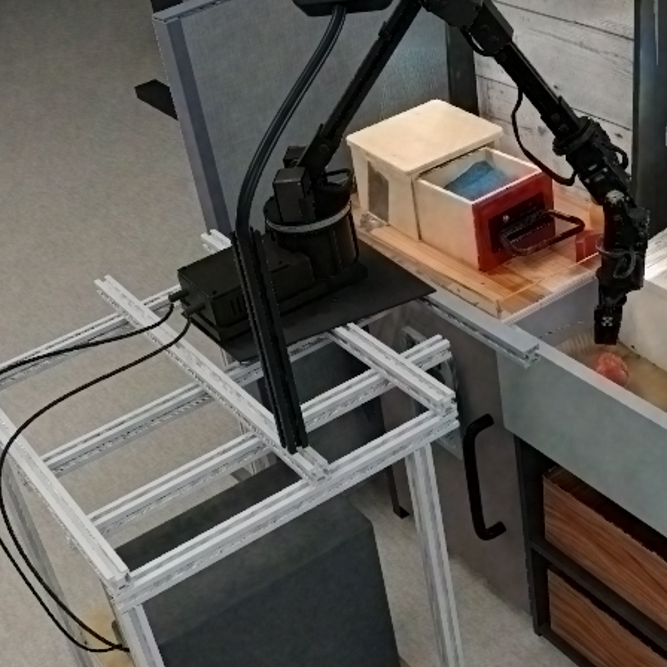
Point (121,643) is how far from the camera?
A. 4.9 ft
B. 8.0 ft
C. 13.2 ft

A

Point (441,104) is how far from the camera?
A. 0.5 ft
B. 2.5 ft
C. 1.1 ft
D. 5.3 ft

D

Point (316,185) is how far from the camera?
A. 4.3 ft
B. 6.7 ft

A

